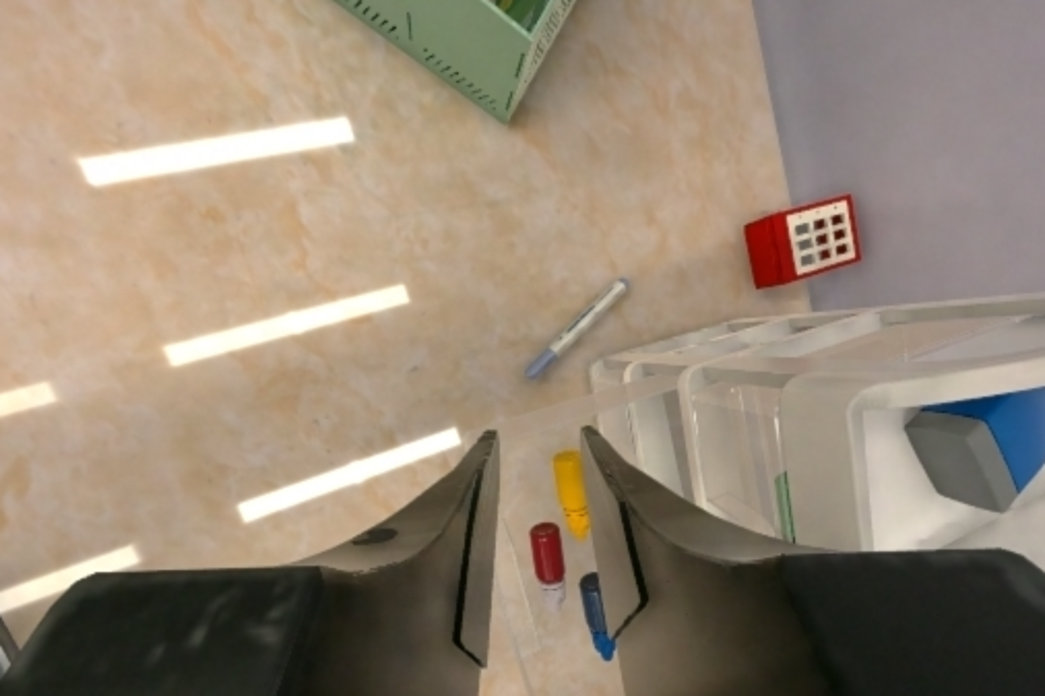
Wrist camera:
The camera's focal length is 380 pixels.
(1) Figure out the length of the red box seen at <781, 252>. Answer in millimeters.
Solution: Looks like 107 mm.
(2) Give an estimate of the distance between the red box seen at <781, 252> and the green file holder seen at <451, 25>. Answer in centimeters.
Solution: I'd say 31.8 cm.
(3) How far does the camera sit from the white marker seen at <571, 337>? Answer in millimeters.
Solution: 325 mm from the camera.
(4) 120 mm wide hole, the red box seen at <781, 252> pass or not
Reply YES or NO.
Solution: YES
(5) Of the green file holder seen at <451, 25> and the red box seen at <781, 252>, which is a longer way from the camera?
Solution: The red box is further.
